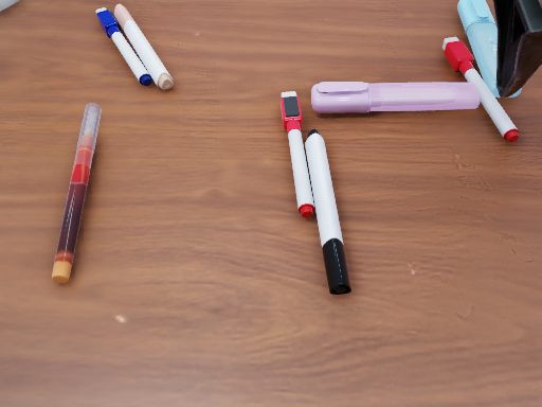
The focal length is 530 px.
I'd like to know the distance between the white marker near 505,131 and the light purple highlighter cap near 354,101.
104 mm
Please give distance of the pen near 68,232 from the spot at 512,355.
254 mm
I'd like the distance from the camera to the light purple highlighter cap near 354,101.
375 mm
What distance separates the white marker near 505,131 from the camera?
358 mm
The spot at 512,355 is how far from the camera?
267 mm
From the camera, how far is the pen near 68,232?
313 mm
Which is the closer of the two, the spot at 314,230 or the spot at 473,371?
the spot at 473,371
